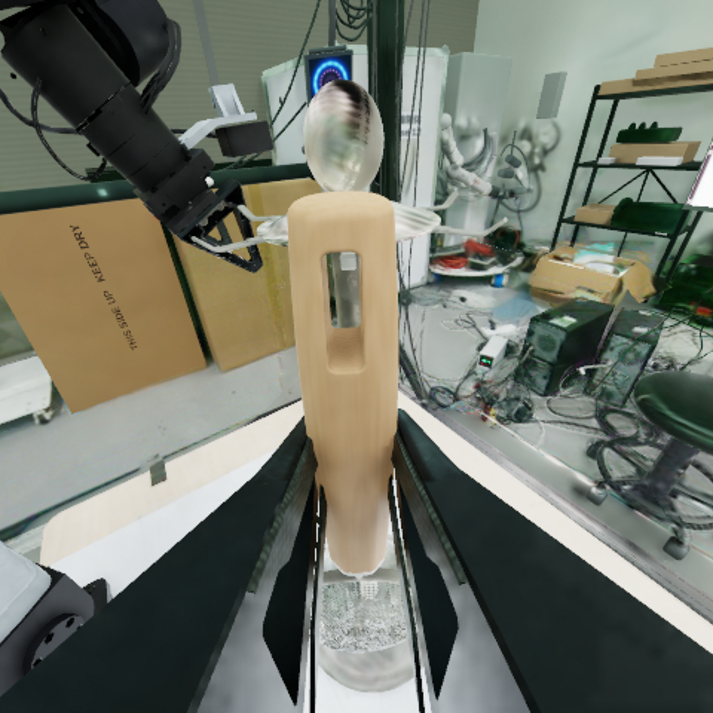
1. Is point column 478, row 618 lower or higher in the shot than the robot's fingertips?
lower
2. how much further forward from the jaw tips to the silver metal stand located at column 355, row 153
7.7 centimeters
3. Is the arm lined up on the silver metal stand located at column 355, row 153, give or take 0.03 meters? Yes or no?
no
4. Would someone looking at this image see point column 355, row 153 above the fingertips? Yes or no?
yes
